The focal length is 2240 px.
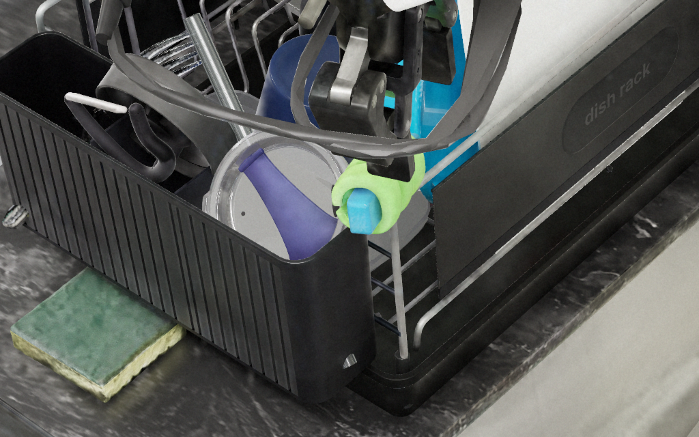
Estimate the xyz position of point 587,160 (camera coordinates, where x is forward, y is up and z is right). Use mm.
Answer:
(1319, 34, 140)

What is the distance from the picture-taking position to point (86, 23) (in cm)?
137.0

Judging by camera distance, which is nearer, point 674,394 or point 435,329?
point 435,329

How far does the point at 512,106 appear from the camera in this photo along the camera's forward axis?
1.230m

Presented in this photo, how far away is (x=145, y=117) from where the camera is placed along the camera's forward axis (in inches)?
47.19

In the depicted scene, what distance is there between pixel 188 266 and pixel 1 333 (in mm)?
178

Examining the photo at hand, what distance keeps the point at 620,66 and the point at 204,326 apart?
28.4cm

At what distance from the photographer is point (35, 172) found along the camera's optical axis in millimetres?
1310

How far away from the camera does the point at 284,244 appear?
47.66 inches

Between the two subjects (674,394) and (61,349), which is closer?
(61,349)

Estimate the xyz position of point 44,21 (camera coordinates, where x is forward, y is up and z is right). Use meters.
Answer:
(1.599, 0.141, -0.217)

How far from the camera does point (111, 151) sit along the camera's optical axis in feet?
4.087

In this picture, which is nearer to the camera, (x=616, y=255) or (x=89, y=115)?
(x=89, y=115)

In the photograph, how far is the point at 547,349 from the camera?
52.59 inches

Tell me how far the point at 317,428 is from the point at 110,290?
16.5cm

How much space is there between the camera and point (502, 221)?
1273mm

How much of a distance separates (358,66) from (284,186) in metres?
0.277
